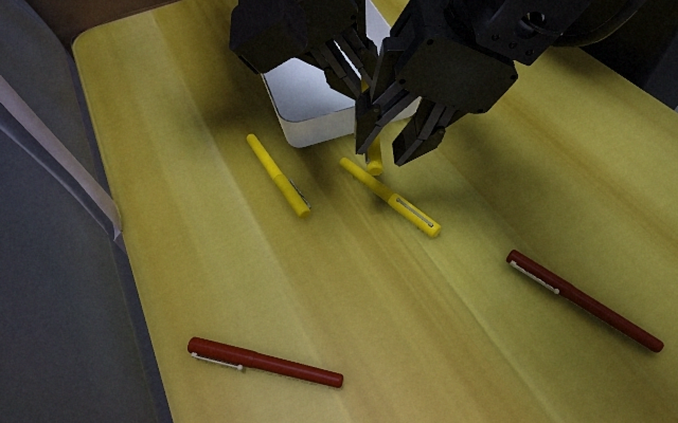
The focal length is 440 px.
**Question:** Which is nearer in depth, the yellow fountain pen located at <270, 168> or the surface at <465, 18>?
**Answer:** In the comparison between the yellow fountain pen located at <270, 168> and the surface at <465, 18>, the closer to the camera is the surface at <465, 18>.

**Question:** What's the depth of the dark red fountain pen located at <274, 365> in this frame?
**Answer:** Seen from the camera, the dark red fountain pen located at <274, 365> lies at a depth of 37.6 centimeters.

**Question:** Is it more than 18 centimeters from the camera to the surface at <42, 355>?
**Answer:** Yes.

**Question:** What's the distance from my viewpoint to the surface at <55, 61>?
**Answer:** In camera coordinates, the surface at <55, 61> has a depth of 61.4 centimeters.

**Question:** Which object has the greater depth, the surface at <370, 20> or the surface at <102, 255>?
**Answer:** Of the surface at <370, 20> and the surface at <102, 255>, the more distant from the viewpoint is the surface at <370, 20>.

**Question:** Give an estimate of the distance between the dark red fountain pen located at <274, 365> and the yellow fountain pen located at <270, 168>.
**Answer:** The direct distance between the dark red fountain pen located at <274, 365> and the yellow fountain pen located at <270, 168> works out to 22.2 centimeters.

**Question:** I need to know if the surface at <587, 22> is closer than 30 centimeters to the camera.
**Answer:** No.

